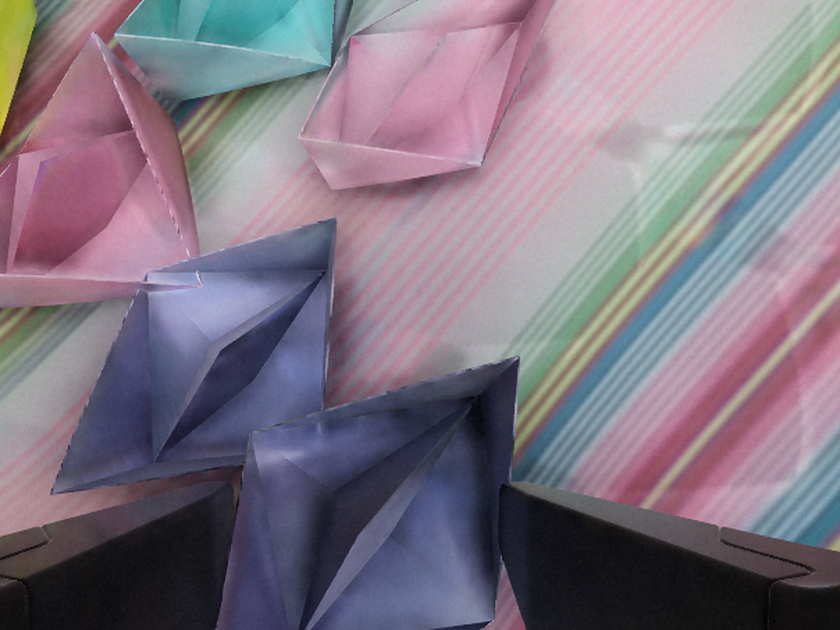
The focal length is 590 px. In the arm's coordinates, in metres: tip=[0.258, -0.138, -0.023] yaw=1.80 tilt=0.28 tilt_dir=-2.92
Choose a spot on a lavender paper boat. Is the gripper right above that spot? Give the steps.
Lavender paper boat: at (143, 417)
Spot straight below the gripper: (359, 504)
Gap right in the image ≈ -0.043 m
Gap up in the image ≈ 0.017 m
Image right, in the arm's axes = (cos(yaw), sin(yaw)) = (cos(1.80), sin(1.80)) = (-0.227, 0.974)
Image up, in the arm's axes = (-sin(yaw), cos(yaw)) = (-0.974, -0.227)
Move = gap right × image right + gap up × image up = -0.043 × (-0.227, 0.974) + 0.017 × (-0.974, -0.227) = (-0.007, -0.046) m
Goal = tip + move = (0.258, -0.138) + (-0.007, -0.046) = (0.251, -0.184) m
Distance to move = √((-0.007)² + (-0.046)²) = 0.047 m
Lined up (within 0.02 m)? 0.047 ≥ 0.02, so no
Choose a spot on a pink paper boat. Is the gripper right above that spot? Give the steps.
Pink paper boat: at (99, 166)
Spot straight below the gripper: (359, 504)
Gap right in the image ≈ -0.054 m
Gap up in the image ≈ 0.068 m
Image right, in the arm's axes = (cos(yaw), sin(yaw)) = (cos(1.80), sin(1.80)) = (-0.227, 0.974)
Image up, in the arm's axes = (-sin(yaw), cos(yaw)) = (-0.974, -0.227)
Move = gap right × image right + gap up × image up = -0.054 × (-0.227, 0.974) + 0.068 × (-0.974, -0.227) = (-0.054, -0.068) m
Goal = tip + move = (0.258, -0.138) + (-0.054, -0.068) = (0.204, -0.206) m
Distance to move = √((-0.054)² + (-0.068)²) = 0.087 m
Lined up (within 0.02 m)? 0.087 ≥ 0.02, so no
